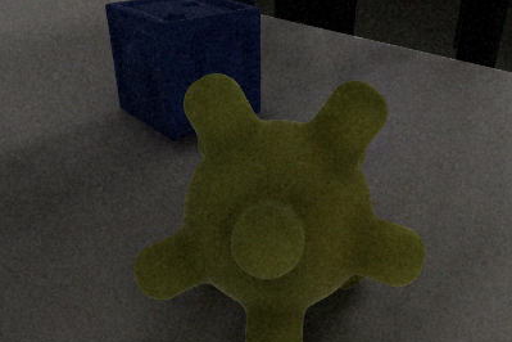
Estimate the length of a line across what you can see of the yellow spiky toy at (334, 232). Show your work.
Real span ≈ 5.7 cm
Edges: (187, 188), (424, 260)
Apparent span = sqrt((424 - 187)^2 + (260 - 188)^2) = 248 px
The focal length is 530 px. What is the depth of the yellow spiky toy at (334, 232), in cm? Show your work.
Distance = focal length * real span / apparent span = 530 * 5.7 / 248 = 12.2 cm
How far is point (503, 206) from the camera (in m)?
0.20
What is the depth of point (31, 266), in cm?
16.8
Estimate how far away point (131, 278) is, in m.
0.16
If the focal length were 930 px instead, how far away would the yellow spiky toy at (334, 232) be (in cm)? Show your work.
Distance = focal length * real span / apparent span = 930 * 5.7 / 248 = 21.4 cm
